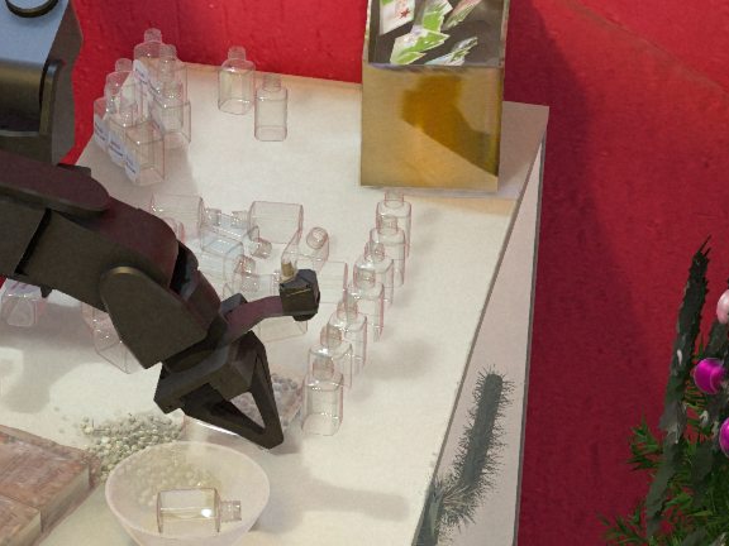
depth order pixel (414, 181) vs pixel (152, 340) - farther	pixel (414, 181)
measured depth of pixel (396, 42)	2.6 m
depth diff pixel (442, 105) - pixel (177, 359)	0.4 m
